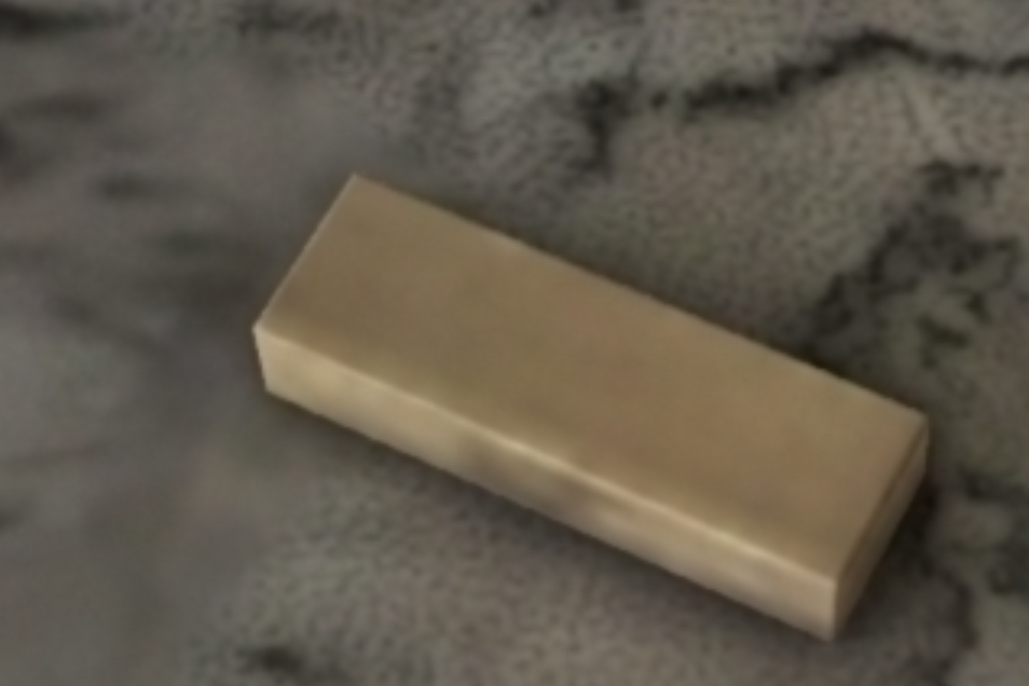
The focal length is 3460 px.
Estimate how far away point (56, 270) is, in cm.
42.4
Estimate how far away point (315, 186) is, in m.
0.429
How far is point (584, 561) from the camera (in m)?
0.404
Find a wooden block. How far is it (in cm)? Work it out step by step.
Pixel: (419, 296)
Opposite edges: (291, 267), (892, 534)
Size in the image = √((892 - 291)² + (534 - 267)²) = 658 px
Actual size ≈ 7.7 cm
Depth = focal length × actual size / size in the image = 3460 × 7.7 / 658 = 40.5 cm
